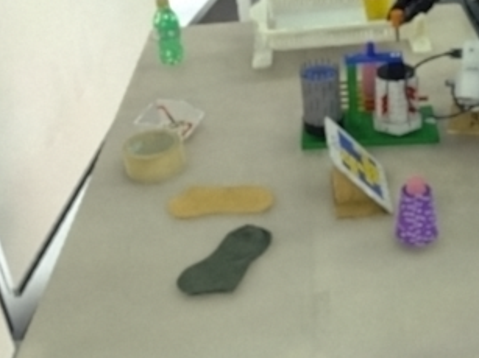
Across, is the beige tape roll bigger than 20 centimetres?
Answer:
Nope
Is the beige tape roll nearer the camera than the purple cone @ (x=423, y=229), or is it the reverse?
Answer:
The purple cone
